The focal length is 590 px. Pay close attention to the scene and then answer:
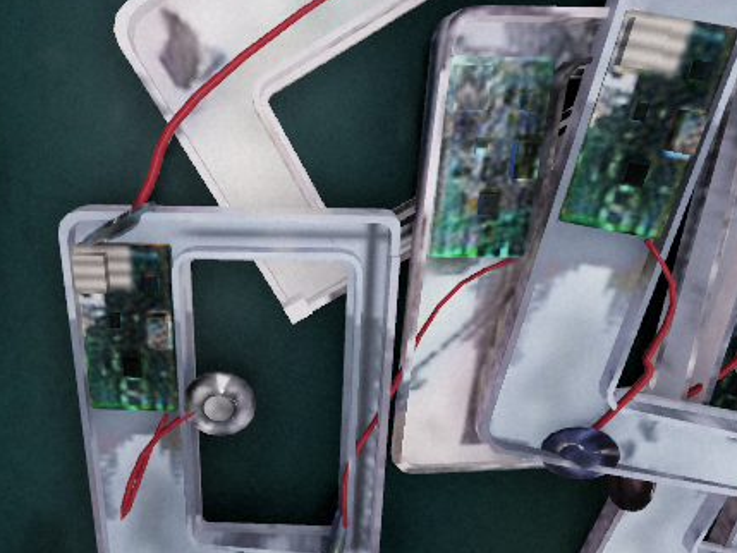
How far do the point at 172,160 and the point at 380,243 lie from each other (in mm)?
43

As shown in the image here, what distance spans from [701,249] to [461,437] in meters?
0.06

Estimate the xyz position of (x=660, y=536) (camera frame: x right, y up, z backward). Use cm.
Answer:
(7.0, -6.4, -16.0)

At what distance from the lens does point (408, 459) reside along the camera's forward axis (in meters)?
0.14

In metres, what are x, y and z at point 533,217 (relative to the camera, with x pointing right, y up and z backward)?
(0.030, 0.012, -0.116)

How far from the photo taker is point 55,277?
112mm

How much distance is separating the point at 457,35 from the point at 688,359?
0.266 feet

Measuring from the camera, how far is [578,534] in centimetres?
16.1

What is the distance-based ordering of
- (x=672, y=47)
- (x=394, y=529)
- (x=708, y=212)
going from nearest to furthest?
(x=672, y=47), (x=708, y=212), (x=394, y=529)

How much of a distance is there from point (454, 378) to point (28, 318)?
91mm

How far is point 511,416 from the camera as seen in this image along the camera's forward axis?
12.9 centimetres

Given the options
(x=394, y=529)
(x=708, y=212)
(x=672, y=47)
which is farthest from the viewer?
(x=394, y=529)

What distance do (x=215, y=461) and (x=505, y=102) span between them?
0.10m

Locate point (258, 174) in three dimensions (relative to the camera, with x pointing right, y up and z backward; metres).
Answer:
(-0.022, 0.020, -0.112)

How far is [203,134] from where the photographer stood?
0.351 ft

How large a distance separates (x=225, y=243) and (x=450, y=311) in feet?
0.16

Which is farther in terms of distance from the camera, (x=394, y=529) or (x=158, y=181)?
(x=394, y=529)

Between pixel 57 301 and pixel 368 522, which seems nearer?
pixel 57 301

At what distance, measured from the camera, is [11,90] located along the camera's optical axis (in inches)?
3.90

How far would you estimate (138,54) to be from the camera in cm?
9.9

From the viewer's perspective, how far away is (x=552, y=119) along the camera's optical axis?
0.11 meters

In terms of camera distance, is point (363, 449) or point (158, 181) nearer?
point (158, 181)

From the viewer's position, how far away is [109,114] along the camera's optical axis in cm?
10.4
